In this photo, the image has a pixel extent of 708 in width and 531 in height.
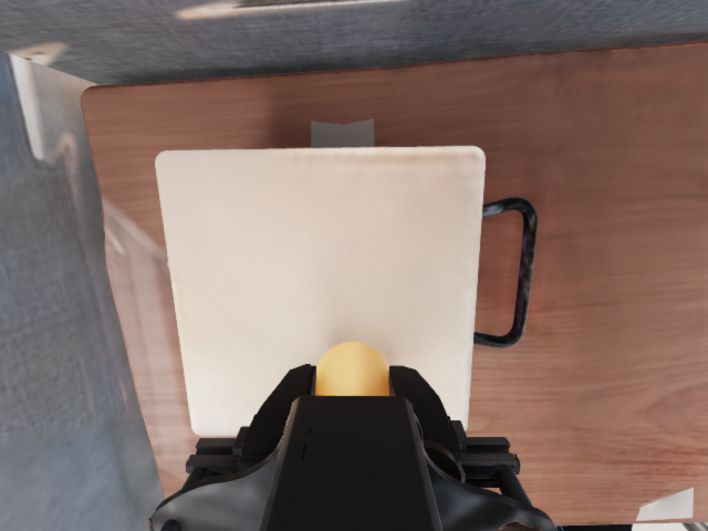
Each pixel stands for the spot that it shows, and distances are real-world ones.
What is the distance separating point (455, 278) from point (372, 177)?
59mm

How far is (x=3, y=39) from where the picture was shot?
188mm

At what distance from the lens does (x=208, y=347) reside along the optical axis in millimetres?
176

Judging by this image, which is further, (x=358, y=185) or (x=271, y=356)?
(x=271, y=356)

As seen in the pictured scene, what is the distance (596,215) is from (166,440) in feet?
1.267

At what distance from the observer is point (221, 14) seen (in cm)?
17.4

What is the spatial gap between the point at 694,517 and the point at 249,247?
44.2 centimetres

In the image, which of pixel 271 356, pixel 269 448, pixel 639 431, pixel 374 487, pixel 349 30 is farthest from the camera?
pixel 639 431

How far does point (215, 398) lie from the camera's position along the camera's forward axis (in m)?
0.183

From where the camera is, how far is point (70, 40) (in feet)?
0.636

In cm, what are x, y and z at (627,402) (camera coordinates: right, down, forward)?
(22.1, 11.0, 28.8)

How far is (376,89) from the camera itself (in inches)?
9.28

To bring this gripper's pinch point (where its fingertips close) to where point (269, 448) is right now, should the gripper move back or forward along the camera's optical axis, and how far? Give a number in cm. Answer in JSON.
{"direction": "back", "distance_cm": 5.1}

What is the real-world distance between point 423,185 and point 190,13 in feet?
0.457

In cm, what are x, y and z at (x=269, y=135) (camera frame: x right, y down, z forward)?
(-5.8, -8.9, 24.5)

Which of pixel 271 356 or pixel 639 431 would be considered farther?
pixel 639 431

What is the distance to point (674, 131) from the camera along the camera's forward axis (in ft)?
0.780

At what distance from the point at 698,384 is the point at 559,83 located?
25.9 cm

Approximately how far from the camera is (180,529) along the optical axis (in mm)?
90

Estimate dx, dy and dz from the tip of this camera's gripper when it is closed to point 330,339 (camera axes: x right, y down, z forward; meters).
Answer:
(-0.011, -0.015, 0.020)

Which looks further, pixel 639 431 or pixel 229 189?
pixel 639 431

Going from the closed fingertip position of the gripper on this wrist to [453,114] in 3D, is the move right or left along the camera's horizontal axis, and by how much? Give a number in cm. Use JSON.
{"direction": "right", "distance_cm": 6.7}

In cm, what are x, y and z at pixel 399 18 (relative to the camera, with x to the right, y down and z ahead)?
(2.4, -13.1, 18.8)

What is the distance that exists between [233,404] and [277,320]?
53 millimetres

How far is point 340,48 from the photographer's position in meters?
0.227

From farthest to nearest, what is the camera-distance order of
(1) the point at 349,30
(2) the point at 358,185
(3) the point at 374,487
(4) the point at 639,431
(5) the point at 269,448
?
(4) the point at 639,431 → (1) the point at 349,30 → (2) the point at 358,185 → (5) the point at 269,448 → (3) the point at 374,487

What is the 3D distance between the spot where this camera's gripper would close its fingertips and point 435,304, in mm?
53
